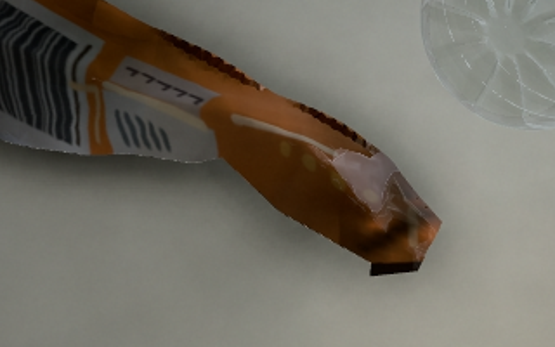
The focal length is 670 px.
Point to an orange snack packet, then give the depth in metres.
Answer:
(37,66), 0.151 metres

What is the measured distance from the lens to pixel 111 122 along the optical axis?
0.507 ft

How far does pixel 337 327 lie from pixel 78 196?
7.5 cm

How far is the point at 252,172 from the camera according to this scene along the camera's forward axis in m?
0.156

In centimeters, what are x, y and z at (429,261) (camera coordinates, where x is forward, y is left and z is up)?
(18.7, -4.2, -2.4)

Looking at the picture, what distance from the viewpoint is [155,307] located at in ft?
0.543

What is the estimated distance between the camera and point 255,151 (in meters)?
0.156

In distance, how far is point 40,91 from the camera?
153 millimetres

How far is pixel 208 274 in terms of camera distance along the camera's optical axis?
171 mm

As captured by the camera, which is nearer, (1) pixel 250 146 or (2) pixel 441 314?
(1) pixel 250 146

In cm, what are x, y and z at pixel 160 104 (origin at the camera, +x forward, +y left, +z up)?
(15.2, 2.7, 1.6)

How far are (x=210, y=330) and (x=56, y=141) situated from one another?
0.197 feet

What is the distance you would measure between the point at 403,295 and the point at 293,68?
6.9 centimetres

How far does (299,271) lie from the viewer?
177 millimetres

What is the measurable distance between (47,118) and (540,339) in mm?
145

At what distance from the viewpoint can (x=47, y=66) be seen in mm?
151
